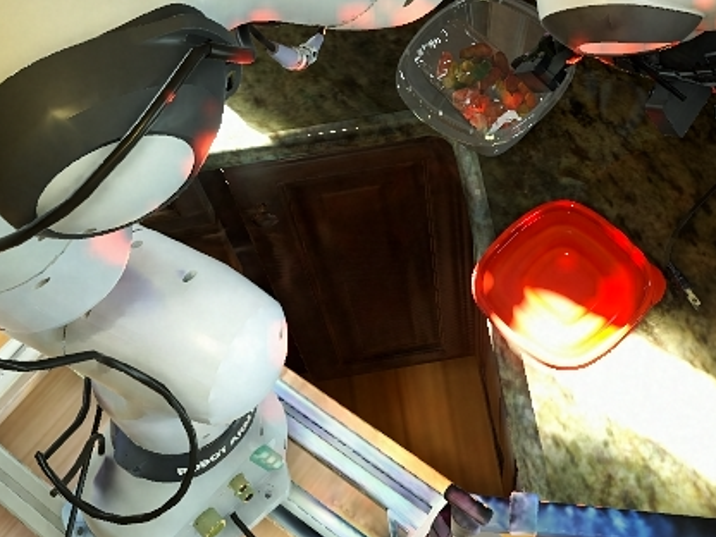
What is the width of the red lunchbox lid? Roughly is fine. Spell it out.
Sixteen centimetres.
what is distance between the red lunchbox lid at x=580, y=307 and the cable at x=689, y=288
Roughly is fine. Spell it out.
Eleven centimetres.
